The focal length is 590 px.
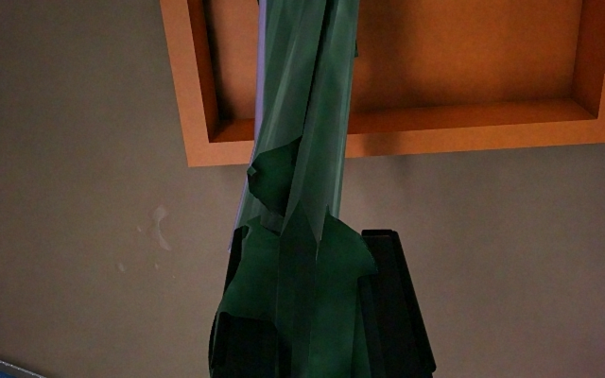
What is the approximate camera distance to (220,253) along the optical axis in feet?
2.12

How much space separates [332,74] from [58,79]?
0.56 m

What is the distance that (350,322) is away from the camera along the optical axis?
3.32 inches

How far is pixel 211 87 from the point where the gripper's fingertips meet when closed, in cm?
47.1

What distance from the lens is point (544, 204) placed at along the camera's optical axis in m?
0.61

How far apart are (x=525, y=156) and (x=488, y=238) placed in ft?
0.32

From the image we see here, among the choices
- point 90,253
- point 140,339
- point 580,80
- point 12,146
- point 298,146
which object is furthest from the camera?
point 140,339

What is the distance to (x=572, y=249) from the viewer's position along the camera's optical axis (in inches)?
24.90

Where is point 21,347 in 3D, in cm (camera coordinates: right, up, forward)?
(-34.0, -19.2, 71.1)

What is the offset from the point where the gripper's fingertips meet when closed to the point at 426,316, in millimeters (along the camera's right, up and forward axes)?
(141, -130, 582)

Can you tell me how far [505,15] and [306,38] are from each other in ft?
1.62

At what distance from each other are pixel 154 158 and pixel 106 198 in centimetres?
7.3

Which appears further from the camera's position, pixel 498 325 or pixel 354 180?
pixel 498 325

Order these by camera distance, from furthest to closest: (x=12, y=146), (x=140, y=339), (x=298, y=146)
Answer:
(x=140, y=339), (x=12, y=146), (x=298, y=146)

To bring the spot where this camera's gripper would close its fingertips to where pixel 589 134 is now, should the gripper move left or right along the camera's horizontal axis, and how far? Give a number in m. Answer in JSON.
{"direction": "right", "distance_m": 0.245}

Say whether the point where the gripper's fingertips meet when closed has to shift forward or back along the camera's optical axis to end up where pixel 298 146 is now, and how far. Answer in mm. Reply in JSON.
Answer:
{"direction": "back", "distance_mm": 24}

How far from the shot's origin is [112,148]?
0.59 metres

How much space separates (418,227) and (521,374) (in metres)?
0.25

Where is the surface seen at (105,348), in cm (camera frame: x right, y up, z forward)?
(-23.8, -19.2, 70.9)

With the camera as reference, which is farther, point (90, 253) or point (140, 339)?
point (140, 339)

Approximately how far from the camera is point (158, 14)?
1.757 feet

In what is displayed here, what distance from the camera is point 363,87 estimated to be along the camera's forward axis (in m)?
0.56

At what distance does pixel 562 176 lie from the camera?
1.954 ft

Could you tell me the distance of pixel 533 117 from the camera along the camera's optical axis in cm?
51.6

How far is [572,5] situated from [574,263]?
27.8cm

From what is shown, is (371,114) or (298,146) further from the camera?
(371,114)

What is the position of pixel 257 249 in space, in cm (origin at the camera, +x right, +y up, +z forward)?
(-0.5, -0.7, 6.6)
